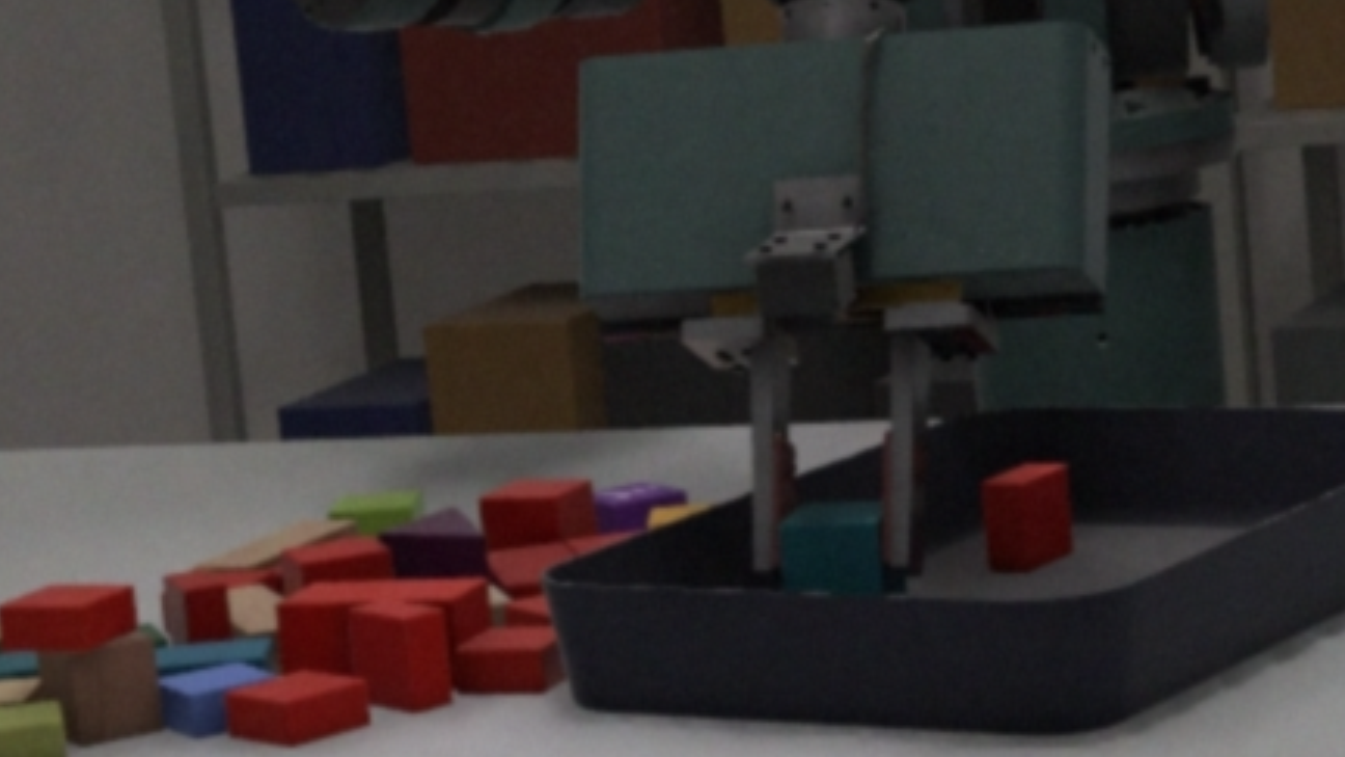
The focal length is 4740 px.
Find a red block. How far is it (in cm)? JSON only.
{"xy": [104, 615], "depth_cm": 137.7}
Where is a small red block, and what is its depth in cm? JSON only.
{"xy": [415, 652], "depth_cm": 137.4}
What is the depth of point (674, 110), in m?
1.40
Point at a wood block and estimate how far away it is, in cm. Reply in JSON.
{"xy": [122, 708], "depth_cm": 138.3}
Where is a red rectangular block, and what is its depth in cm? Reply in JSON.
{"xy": [1038, 499], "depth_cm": 147.7}
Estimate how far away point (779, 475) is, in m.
1.38
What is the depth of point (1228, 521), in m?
1.51
